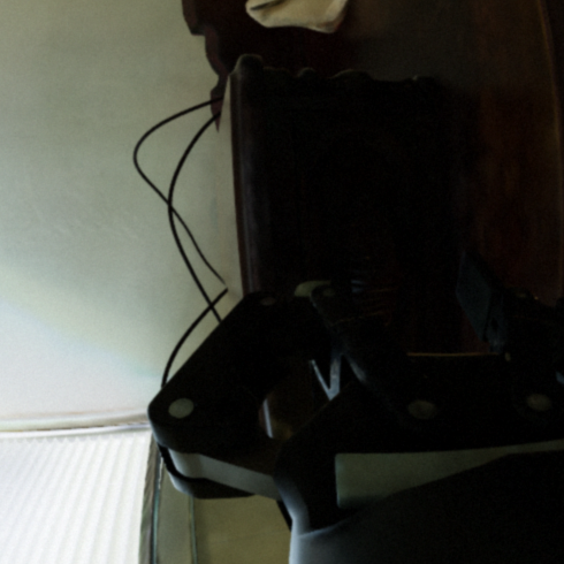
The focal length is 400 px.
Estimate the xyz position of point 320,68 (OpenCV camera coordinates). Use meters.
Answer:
(0.037, -0.241, 0.411)

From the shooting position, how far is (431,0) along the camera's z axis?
0.191m

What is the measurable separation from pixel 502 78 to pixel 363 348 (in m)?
0.151

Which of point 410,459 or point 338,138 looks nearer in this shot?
point 410,459

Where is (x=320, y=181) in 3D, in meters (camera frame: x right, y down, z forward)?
(0.020, -0.053, 0.207)

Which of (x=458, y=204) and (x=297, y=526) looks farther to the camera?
(x=458, y=204)

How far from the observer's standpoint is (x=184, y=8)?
48.5 cm

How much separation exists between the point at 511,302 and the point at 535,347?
31 millimetres

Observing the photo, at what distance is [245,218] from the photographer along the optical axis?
0.199 meters

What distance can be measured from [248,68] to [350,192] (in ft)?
0.282

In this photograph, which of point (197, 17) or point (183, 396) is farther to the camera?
point (197, 17)

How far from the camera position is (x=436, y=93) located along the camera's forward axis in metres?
0.208

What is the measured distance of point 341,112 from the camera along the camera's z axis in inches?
8.21

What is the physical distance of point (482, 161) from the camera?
17.9 centimetres

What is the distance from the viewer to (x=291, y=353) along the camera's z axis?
0.403 ft

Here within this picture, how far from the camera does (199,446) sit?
3.08 inches

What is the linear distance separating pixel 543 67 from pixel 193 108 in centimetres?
30.2
